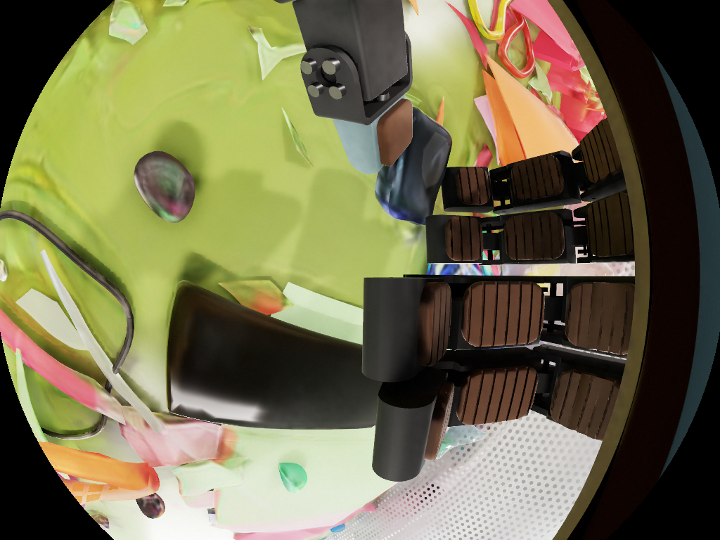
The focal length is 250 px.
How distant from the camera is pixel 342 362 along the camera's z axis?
14.2 centimetres

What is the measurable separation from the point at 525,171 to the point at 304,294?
0.398 ft

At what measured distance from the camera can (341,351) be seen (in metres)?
0.139

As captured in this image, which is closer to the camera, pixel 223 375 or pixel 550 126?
pixel 223 375

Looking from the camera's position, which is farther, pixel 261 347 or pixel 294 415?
pixel 294 415

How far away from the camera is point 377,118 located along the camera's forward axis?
0.201 feet

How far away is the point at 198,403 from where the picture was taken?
105mm

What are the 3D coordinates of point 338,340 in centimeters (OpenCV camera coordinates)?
(-1.2, 4.0, 14.0)

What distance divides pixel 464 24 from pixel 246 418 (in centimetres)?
30.9

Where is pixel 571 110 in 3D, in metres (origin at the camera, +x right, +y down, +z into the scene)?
(0.271, -0.204, 0.194)

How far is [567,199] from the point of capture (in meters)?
0.075

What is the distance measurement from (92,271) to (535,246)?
187 mm

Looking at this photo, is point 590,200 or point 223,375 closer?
point 590,200

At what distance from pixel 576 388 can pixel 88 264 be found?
18.7 centimetres

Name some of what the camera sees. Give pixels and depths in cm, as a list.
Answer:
- black phone [211,334]: 10.0 cm
- glue stick [103,360]: 7.6 cm
- glue gun cable [120,298]: 7.7 cm
- red paper strip [108,402]: 7.7 cm

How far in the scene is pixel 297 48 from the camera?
0.081m

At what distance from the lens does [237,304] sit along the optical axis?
10.6 centimetres

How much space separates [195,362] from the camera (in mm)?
99
